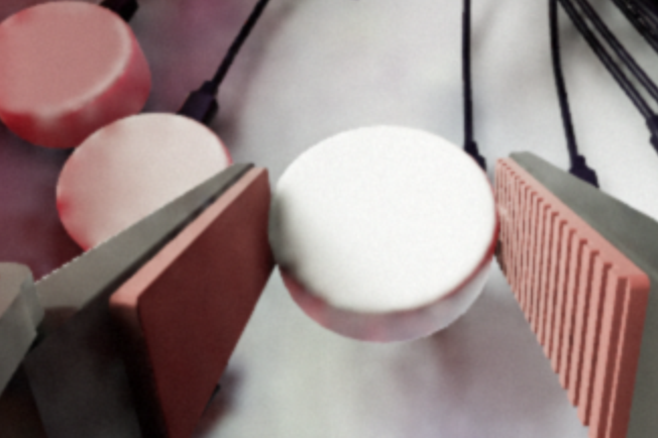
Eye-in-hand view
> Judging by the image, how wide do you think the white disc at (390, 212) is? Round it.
5 cm
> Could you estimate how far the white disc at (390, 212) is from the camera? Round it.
12 cm
